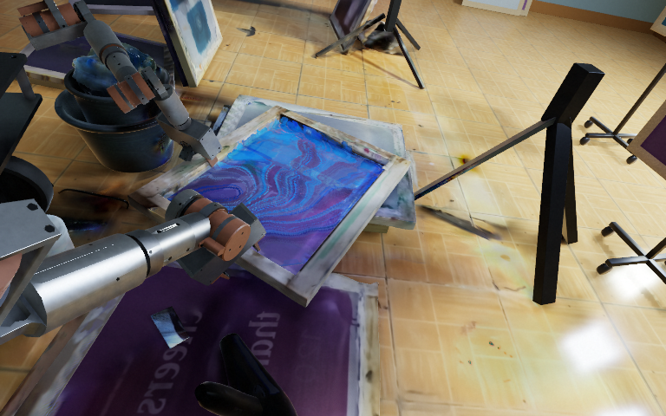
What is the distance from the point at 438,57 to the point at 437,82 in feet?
1.152

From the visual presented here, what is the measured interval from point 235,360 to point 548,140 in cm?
87.8

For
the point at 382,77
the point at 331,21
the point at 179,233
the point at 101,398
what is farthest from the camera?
the point at 331,21

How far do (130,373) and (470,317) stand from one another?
76.5 centimetres

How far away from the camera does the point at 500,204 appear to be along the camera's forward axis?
4.401ft

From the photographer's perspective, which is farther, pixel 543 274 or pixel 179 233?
pixel 543 274

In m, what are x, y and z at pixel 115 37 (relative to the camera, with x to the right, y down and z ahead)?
(-0.480, -0.376, 0.863)

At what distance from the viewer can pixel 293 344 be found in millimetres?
806

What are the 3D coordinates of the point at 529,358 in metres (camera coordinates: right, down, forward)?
(0.466, 0.357, 0.927)

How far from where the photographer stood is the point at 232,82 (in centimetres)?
164.9

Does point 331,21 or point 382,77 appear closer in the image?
point 382,77

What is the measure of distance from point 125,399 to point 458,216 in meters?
1.008

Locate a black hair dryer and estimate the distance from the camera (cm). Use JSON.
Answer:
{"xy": [222, 399], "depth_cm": 53.6}

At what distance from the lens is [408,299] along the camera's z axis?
99.2 cm

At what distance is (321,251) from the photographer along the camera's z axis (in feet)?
2.905

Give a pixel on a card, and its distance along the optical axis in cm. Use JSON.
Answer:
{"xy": [179, 334], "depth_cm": 77.9}

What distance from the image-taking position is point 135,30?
1.852 metres

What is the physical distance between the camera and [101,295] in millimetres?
347

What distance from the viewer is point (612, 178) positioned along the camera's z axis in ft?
5.239
